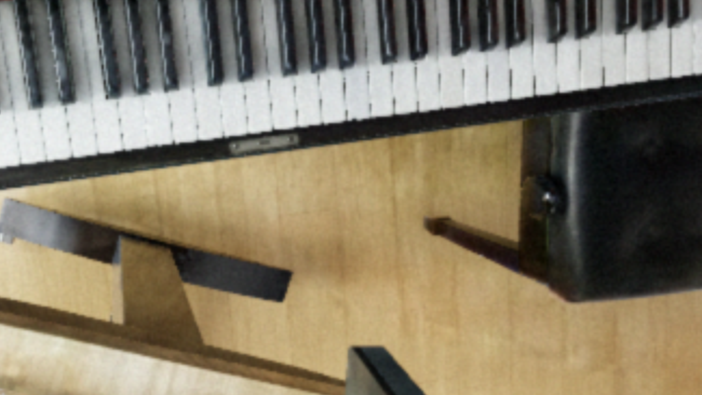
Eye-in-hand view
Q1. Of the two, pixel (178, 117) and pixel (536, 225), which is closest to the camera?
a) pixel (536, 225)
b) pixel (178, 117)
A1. b

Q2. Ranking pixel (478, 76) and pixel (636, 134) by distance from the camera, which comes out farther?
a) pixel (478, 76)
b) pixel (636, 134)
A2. b

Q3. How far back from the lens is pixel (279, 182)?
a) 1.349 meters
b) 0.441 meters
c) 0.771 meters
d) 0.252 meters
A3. a

